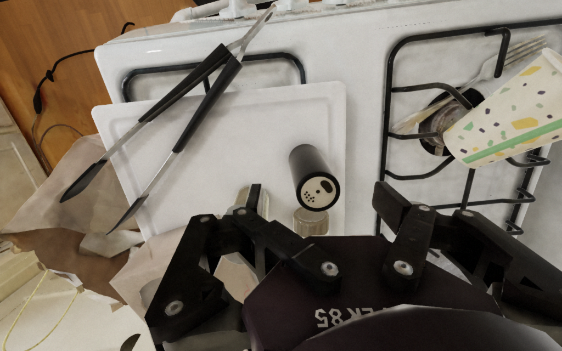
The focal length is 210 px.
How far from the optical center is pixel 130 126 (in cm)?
24.2

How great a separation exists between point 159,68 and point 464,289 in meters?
0.327

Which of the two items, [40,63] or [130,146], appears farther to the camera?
[40,63]

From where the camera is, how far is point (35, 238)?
380 millimetres

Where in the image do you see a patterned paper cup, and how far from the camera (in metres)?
[489, 138], 0.231 metres

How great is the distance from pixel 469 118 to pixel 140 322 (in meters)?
1.014

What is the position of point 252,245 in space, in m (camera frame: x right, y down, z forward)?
(-0.015, 0.037, 0.113)

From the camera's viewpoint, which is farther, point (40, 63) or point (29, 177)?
point (29, 177)

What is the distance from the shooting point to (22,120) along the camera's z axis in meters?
1.152

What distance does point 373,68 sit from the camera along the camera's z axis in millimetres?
263

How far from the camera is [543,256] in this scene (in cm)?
37.7

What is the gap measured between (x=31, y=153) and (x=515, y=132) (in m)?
1.907

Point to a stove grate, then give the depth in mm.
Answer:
(491,29), 246 mm

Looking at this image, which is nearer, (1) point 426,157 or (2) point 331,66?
(2) point 331,66

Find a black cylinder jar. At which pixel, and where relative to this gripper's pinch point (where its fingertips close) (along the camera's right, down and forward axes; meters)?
(307, 162), offset (-0.004, -0.021, 0.022)

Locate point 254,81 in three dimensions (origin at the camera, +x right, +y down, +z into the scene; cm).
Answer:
(-3.6, -12.8, 28.9)

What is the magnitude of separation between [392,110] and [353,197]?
0.457ft

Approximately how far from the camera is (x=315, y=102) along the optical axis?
239mm

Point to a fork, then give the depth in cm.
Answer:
(405, 126), 31.4 cm

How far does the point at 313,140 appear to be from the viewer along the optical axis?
0.831 ft

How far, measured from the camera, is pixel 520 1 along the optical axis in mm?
242
